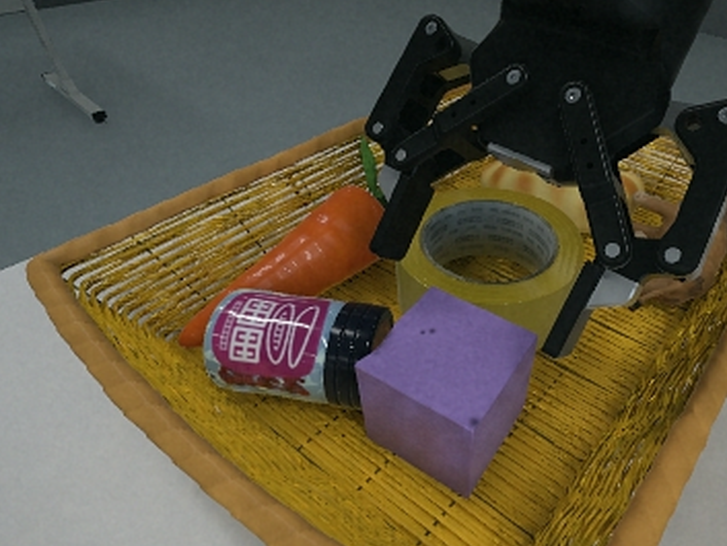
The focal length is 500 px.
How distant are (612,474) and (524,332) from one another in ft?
0.224

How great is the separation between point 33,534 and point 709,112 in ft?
1.030

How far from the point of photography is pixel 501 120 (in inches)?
7.43

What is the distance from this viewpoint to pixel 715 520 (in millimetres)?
196

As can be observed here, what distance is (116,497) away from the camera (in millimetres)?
255

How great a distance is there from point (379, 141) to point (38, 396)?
0.228 metres

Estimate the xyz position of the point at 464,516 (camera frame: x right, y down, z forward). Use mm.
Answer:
(49, 108, 215)

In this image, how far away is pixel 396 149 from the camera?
0.217 meters

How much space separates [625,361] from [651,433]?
0.087 meters

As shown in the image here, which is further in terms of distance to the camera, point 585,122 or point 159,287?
point 159,287

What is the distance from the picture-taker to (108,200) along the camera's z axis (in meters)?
1.917

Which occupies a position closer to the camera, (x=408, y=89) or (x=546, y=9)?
(x=546, y=9)

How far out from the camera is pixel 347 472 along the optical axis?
0.784ft

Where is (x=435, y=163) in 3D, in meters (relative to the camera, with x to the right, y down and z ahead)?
(0.037, -0.050, 0.227)

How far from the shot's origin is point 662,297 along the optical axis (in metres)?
0.279

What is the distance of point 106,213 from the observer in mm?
1859

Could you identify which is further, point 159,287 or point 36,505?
point 159,287
